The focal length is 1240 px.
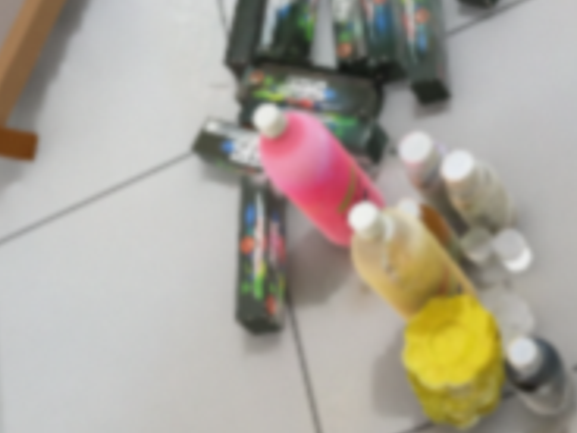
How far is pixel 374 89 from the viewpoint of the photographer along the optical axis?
126.5 cm

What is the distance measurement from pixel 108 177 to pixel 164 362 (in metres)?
0.255

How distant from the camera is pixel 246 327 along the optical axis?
121.4 centimetres

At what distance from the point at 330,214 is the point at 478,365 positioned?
23.0cm

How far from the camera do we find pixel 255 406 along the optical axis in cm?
119.9

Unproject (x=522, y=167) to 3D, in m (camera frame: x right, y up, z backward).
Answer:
(0.224, 0.047, -1.185)

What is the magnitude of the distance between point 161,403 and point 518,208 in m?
0.404

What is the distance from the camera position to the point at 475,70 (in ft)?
4.125

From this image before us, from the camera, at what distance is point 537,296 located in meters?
1.120

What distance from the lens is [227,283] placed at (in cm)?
127.7

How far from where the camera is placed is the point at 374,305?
3.904 ft

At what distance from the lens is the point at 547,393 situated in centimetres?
102.2

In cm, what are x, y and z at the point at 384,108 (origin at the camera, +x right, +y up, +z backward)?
(10.0, 11.3, -128.7)
